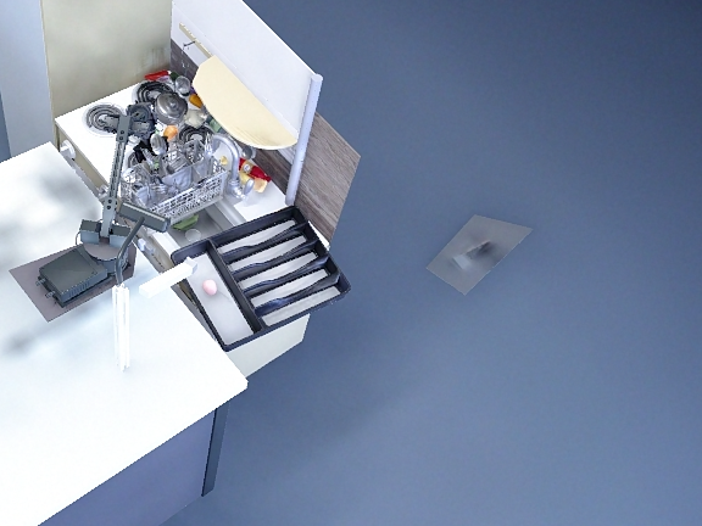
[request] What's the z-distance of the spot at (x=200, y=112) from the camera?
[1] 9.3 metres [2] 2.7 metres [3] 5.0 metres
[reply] [2] 2.7 metres
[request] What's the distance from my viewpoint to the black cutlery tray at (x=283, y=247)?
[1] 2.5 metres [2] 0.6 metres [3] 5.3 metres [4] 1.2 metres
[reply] [1] 2.5 metres
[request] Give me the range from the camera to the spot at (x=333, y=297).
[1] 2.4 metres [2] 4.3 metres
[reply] [1] 2.4 metres
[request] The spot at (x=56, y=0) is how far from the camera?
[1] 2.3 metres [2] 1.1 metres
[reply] [1] 2.3 metres
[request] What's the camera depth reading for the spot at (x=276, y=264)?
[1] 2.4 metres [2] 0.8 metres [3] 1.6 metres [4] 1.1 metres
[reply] [1] 2.4 metres
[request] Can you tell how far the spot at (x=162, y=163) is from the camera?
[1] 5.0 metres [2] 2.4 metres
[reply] [2] 2.4 metres
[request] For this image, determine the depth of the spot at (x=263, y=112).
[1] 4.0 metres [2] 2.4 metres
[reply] [2] 2.4 metres
